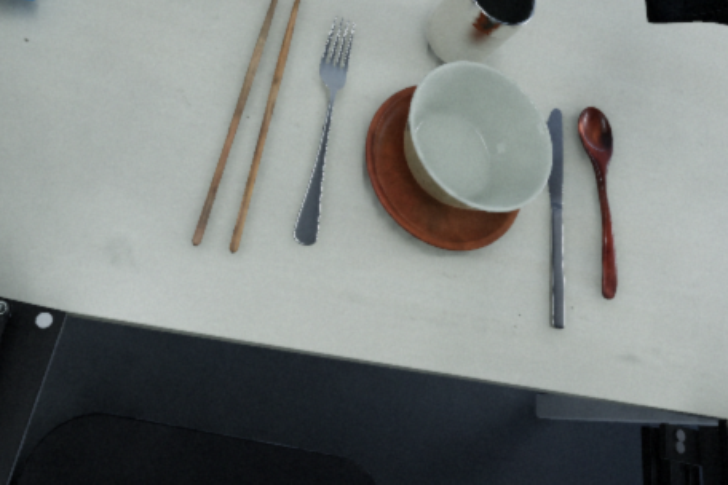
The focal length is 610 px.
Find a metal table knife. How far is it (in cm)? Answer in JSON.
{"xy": [554, 126], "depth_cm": 57.9}
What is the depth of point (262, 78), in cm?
49.3
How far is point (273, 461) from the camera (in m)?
0.91
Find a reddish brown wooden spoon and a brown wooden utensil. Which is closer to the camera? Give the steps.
Reddish brown wooden spoon: pixel (591, 126), depth ~ 59.2 cm
Brown wooden utensil: pixel (248, 75), depth ~ 48.1 cm
Compare the depths: 48.1 < 59.2
Answer: brown wooden utensil
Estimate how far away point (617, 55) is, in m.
0.65
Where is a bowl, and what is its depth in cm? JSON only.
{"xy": [468, 153], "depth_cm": 51.4}
